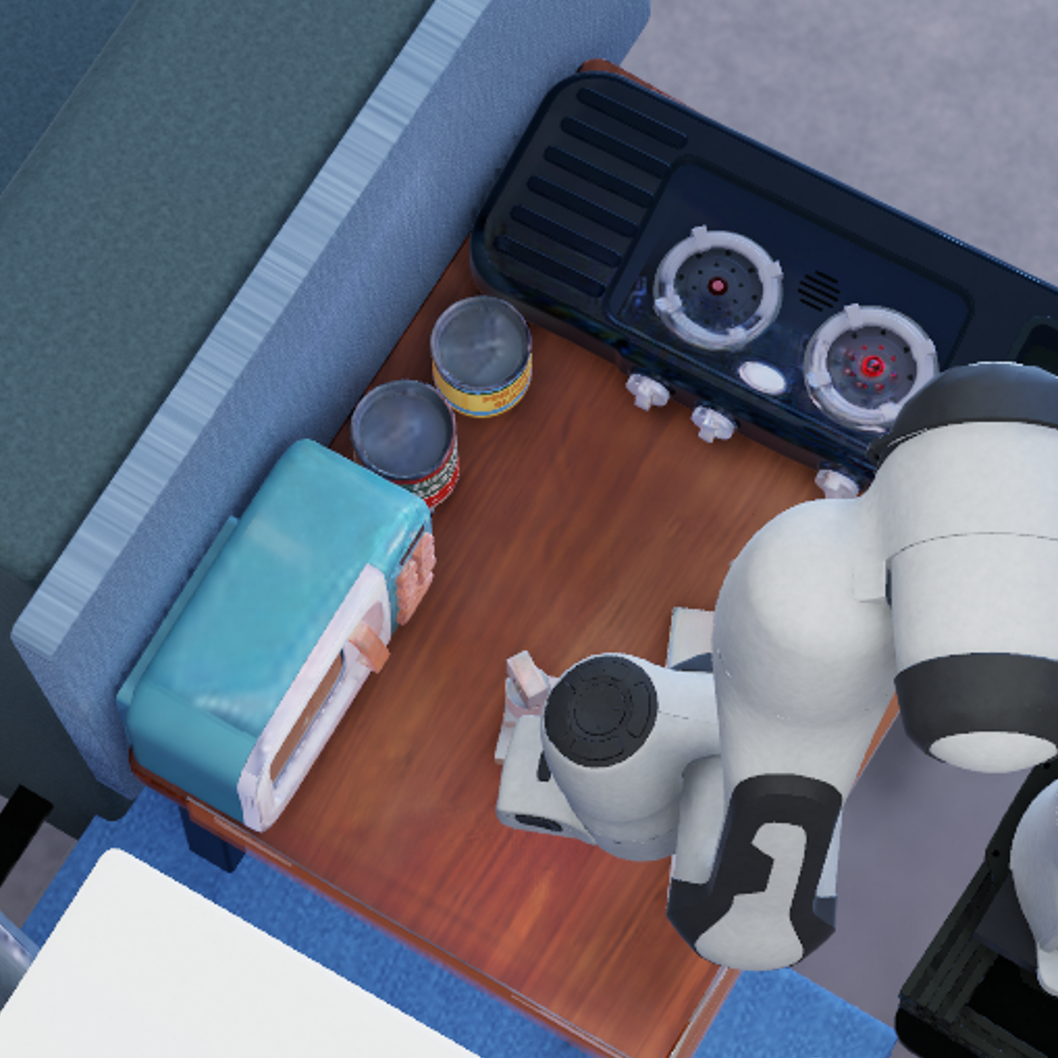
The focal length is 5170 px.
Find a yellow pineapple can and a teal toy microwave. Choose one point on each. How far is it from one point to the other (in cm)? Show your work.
Yellow pineapple can: at (477, 387), depth: about 338.7 cm
Teal toy microwave: at (248, 620), depth: about 323.0 cm
Gap across the image: about 19.9 cm
Depth gap = 338.7 - 323.0 = 15.7 cm
Distance = sqrt(gap across the image^2 + depth gap^2) = sqrt(19.9^2 + 15.7^2) = 25.3 cm
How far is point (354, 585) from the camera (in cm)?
324.0
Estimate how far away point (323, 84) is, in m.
3.186
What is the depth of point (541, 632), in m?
3.399
